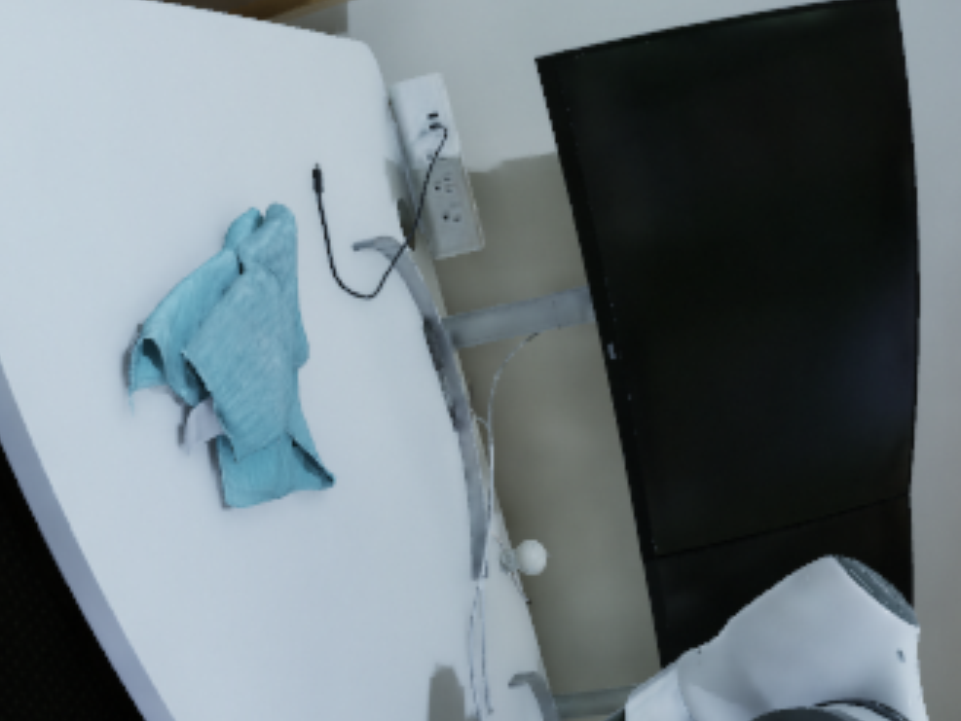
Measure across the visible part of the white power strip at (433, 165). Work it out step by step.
Physical span: about 21.8 cm
Opposite edges: (412, 79), (456, 253)
Apparent span = sqrt((456 - 412)^2 + (253 - 79)^2) = 179 px
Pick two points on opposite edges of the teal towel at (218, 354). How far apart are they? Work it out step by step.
Physical span: about 12.8 cm
Opposite edges: (205, 262), (242, 507)
Apparent span = sqrt((242 - 205)^2 + (507 - 262)^2) = 248 px
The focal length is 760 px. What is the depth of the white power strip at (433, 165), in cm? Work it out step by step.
Distance = focal length * physical span / apparent span = 760 * 21.8 / 179 = 92.6 cm
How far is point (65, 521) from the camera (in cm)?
25.9
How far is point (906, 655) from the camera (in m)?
0.339
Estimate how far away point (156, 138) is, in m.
0.380
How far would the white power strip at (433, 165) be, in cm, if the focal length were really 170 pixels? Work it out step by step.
Distance = focal length * physical span / apparent span = 170 * 21.8 / 179 = 20.7 cm
